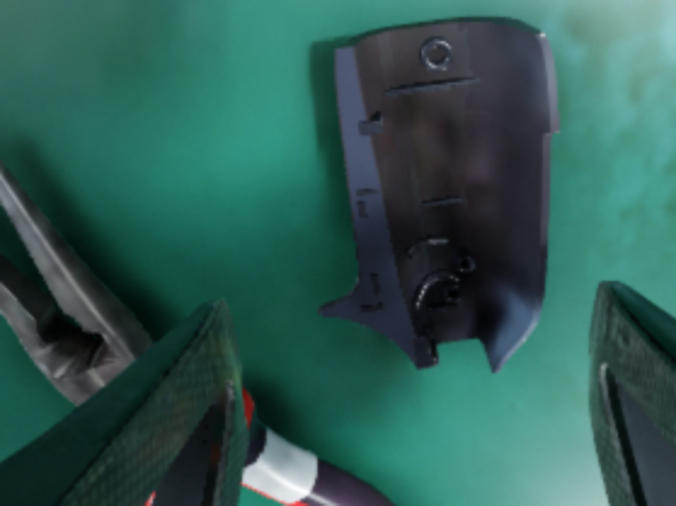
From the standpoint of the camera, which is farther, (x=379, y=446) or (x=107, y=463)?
(x=379, y=446)

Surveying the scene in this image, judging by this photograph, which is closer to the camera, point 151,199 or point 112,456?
point 112,456

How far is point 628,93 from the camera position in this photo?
110mm

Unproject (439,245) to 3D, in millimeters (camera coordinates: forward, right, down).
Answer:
(128, 21, -2)

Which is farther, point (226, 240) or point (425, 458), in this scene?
point (425, 458)

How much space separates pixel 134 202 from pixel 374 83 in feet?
0.181

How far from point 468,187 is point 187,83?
0.056 meters

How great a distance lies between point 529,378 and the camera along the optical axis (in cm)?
15.3

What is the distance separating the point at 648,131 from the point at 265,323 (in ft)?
0.299

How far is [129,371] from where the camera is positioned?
0.260 ft

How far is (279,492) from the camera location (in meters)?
0.157

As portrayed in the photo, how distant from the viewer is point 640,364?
0.247 feet

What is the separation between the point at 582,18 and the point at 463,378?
0.088m

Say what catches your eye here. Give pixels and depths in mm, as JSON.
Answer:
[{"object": "needle nose pliers", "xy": [98, 311], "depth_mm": 133}]

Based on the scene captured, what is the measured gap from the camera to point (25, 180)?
128 mm

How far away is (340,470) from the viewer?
167 mm

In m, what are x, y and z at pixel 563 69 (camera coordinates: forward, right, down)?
(0.108, 0.042, -0.034)

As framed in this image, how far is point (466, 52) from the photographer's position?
0.103m
